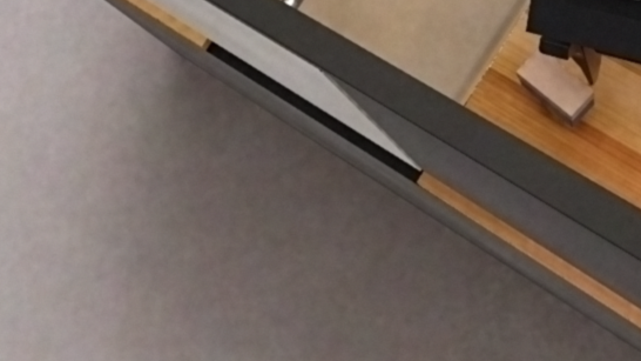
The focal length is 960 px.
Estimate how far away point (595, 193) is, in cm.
41.1
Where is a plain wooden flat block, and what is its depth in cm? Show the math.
Location: (540, 69)
Opposite edges: (526, 60), (584, 107)
Span in the image = sqrt((584 - 526)**2 + (107 - 60)**2) = 75 px
Real span ~ 6.1 cm
Depth = focal length * real span / span in the image = 960 * 6.1 / 75 = 78.1 cm
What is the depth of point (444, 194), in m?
0.85
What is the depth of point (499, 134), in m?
0.43
